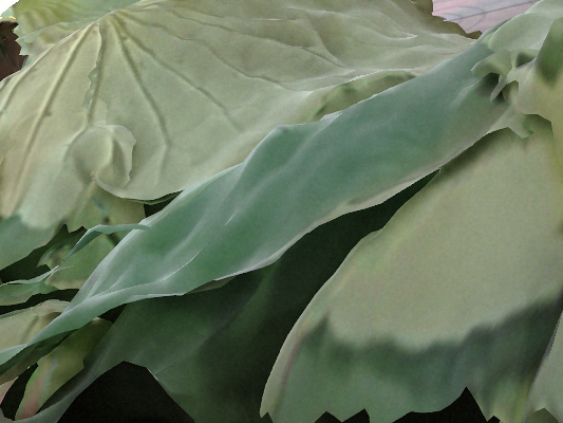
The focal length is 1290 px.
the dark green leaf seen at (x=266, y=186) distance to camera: 689 millimetres.
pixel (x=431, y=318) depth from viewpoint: 544 millimetres.
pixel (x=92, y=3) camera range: 1145 millimetres.
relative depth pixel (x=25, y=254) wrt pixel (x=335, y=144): 183 millimetres.
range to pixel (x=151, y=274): 710 millimetres.
